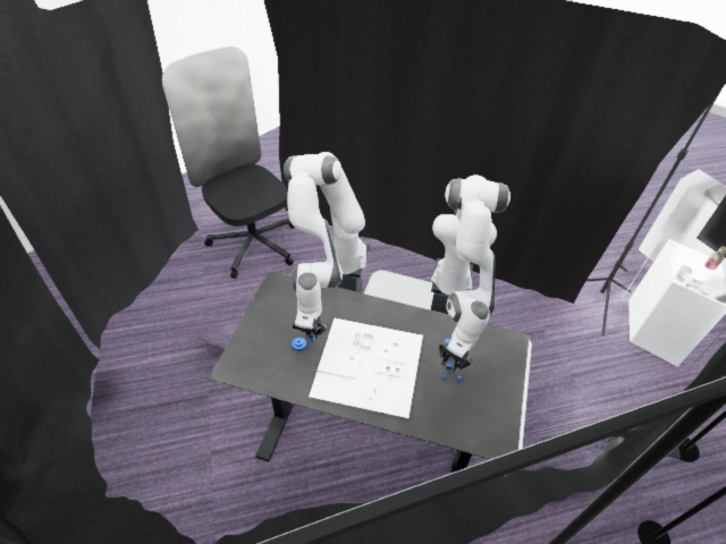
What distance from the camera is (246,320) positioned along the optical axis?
218.6 centimetres

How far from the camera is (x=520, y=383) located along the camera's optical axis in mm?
2016

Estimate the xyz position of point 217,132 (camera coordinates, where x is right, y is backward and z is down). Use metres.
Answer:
(-0.866, -3.043, -0.832)

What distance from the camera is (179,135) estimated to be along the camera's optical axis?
9.526 ft

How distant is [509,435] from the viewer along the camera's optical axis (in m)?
1.869

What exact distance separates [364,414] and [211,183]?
1.966 metres

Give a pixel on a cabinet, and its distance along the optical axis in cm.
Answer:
(657, 303), 281.4 cm

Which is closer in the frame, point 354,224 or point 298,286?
point 298,286

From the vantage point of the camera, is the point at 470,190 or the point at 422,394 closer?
the point at 470,190

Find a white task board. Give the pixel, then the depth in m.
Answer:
(371, 362), 2.056 m

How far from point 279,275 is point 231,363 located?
0.491 meters

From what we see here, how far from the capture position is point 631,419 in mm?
586

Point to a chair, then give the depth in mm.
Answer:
(222,167), 3269 mm

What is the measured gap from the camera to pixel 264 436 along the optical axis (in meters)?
2.583

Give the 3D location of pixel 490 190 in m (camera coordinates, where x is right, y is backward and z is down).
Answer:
(0.432, -1.733, -0.274)

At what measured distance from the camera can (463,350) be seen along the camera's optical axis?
179.6 cm

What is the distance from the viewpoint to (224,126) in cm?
304.5

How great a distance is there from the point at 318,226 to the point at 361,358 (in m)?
0.586

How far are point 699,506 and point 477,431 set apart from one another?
0.988 meters

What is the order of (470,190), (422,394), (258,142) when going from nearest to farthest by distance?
(470,190) < (422,394) < (258,142)
